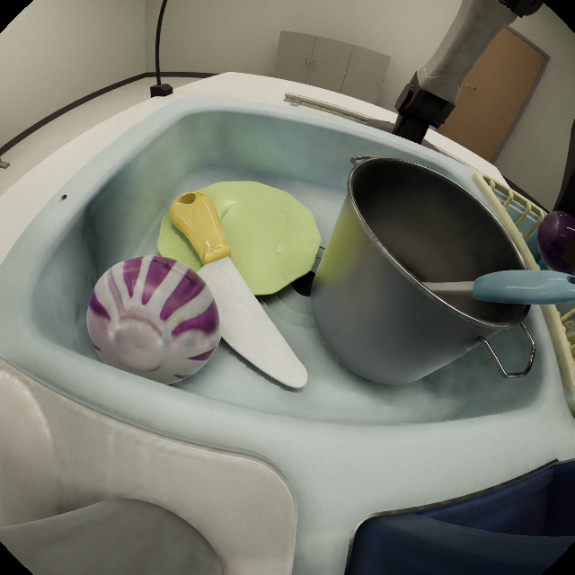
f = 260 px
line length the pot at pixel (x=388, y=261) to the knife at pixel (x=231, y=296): 3.1 inches
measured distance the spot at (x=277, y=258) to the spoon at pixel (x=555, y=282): 5.5 inches
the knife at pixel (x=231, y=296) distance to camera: 5.0 inches
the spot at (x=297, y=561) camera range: 1.3 inches
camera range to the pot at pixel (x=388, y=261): 2.9 inches
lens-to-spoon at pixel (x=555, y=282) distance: 2.3 inches
